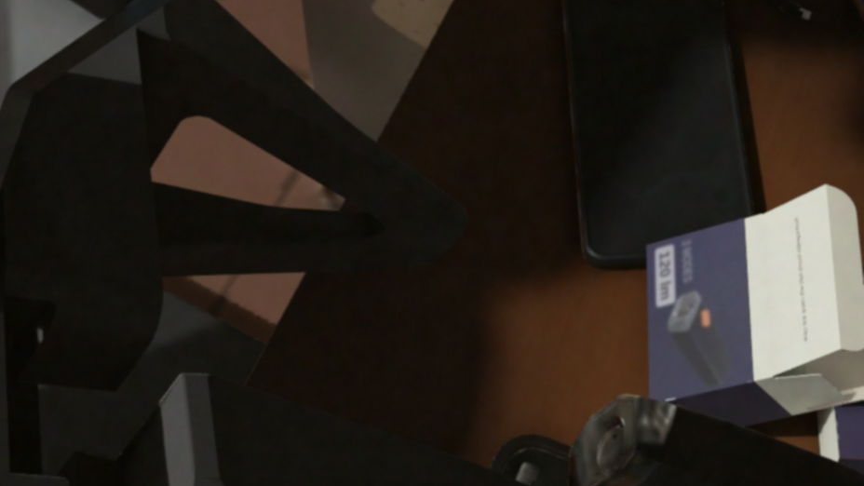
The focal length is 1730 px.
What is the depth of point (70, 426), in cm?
137.6
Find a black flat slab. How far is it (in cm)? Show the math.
Pixel: (660, 137)
Endpoints: (571, 118), (738, 105)
Size in the image = sqrt((738 - 571)**2 + (118 - 105)**2) = 168 px
Real size ~ 7.7 cm
Depth = focal length * real size / size in the image = 1730 * 7.7 / 168 = 79.3 cm
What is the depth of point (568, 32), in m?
0.824
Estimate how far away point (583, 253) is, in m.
0.758
